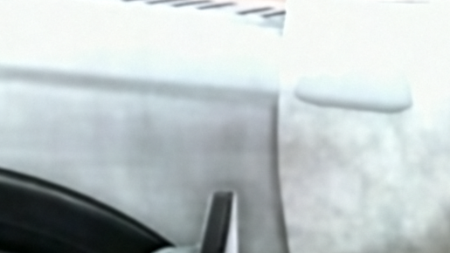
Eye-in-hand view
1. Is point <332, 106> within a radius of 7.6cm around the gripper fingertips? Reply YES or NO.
YES
